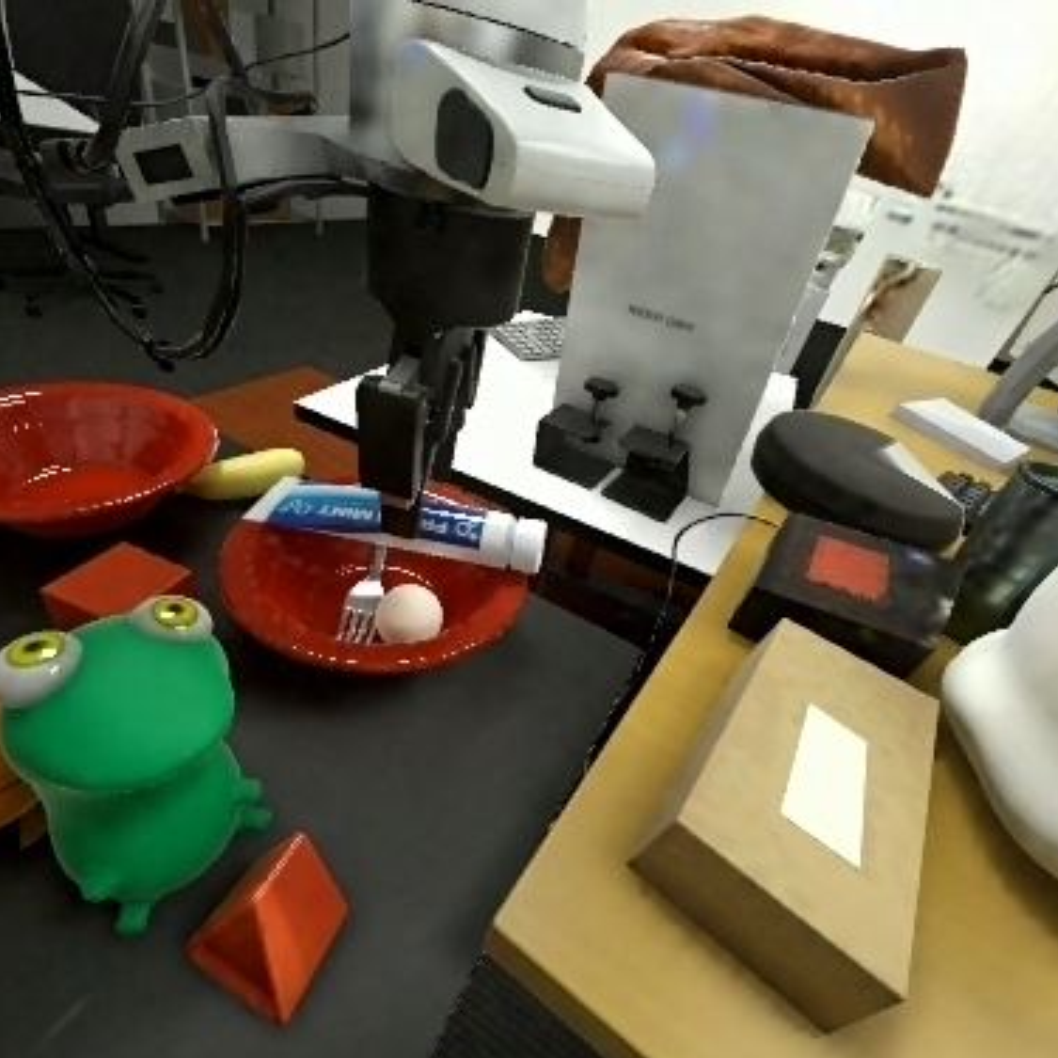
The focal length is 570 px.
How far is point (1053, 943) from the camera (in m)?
0.252
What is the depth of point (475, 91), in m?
0.174
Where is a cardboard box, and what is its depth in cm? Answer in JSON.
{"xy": [825, 771], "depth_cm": 25.2}
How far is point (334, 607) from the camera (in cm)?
36.5
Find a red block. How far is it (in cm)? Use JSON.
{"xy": [286, 909], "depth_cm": 20.7}
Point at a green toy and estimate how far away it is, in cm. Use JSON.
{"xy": [128, 692], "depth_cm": 18.1}
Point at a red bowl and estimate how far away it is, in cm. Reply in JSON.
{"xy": [60, 444], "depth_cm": 42.4}
